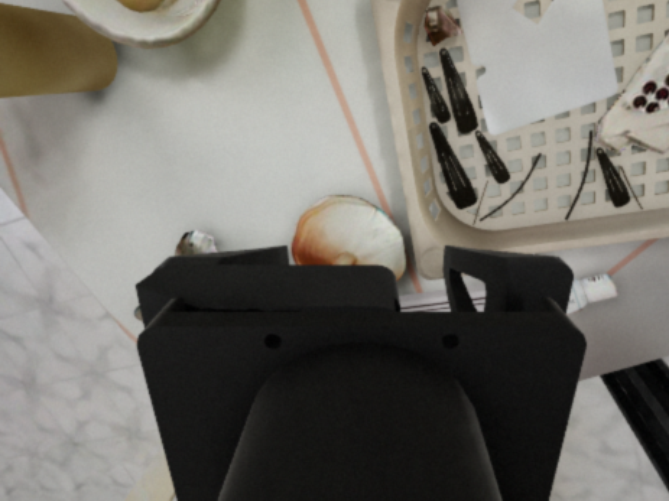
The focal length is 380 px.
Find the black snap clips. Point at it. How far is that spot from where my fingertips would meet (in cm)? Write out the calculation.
Where the fingertips would meet: pixel (366, 258), depth ≈ 19.2 cm
Black snap clips: pixel (448, 67), depth ≈ 22.0 cm
Ahead = object depth - fingertip depth = 22.0 - 19.2 = 2.8 cm
Right of the fingertips ≈ 4.7 cm
Down from the fingertips ≈ -10.7 cm
Total distance = √(ahead² + right² + down²) = √(2.8² + 4.7² + (-10.7)²) = 12.0 cm
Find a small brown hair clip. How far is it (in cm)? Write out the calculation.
Location: (448, 26)
Edge pixels: (425, 29), (453, 17)
Span in pixels = √((453 - 425)² + (29 - 17)²) = 30 px
Actual span ≈ 1.5 cm
Distance from the camera = focal length · actual span / span in pixels = 380 · 1.5 / 30 = 19.0 cm
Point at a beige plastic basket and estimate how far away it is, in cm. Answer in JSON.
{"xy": [545, 230], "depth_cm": 24.7}
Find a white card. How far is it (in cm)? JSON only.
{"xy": [571, 49], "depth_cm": 21.1}
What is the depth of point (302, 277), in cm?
10.6
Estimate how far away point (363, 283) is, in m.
0.10
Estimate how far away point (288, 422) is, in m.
0.07
